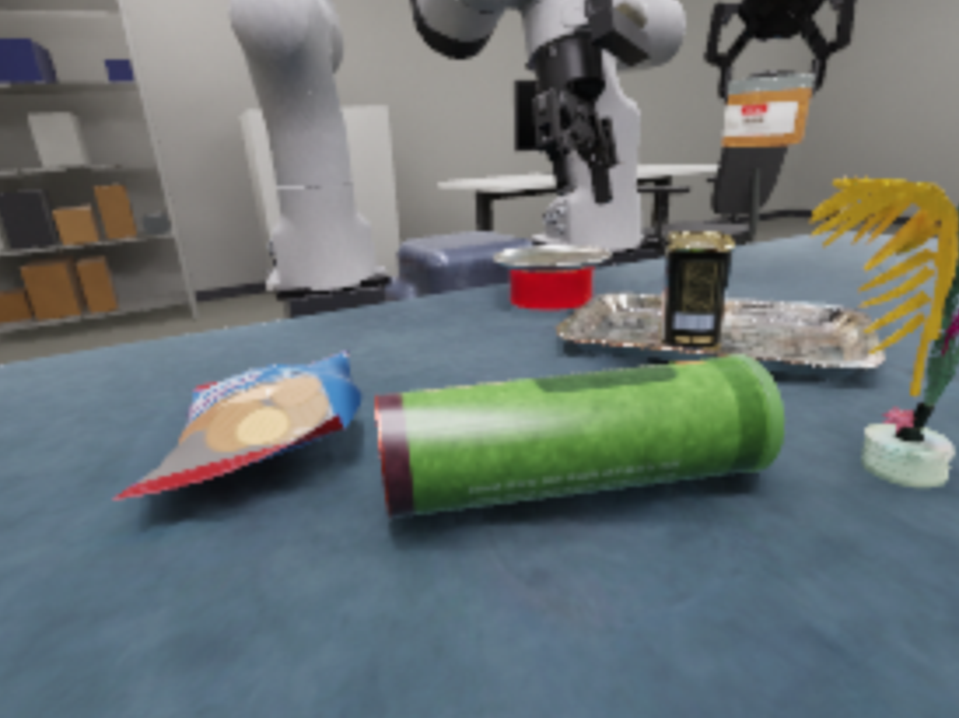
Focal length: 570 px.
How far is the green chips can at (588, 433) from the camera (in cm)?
28.7
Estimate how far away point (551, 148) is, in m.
0.61
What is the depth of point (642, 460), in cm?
28.7
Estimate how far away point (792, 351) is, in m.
0.49
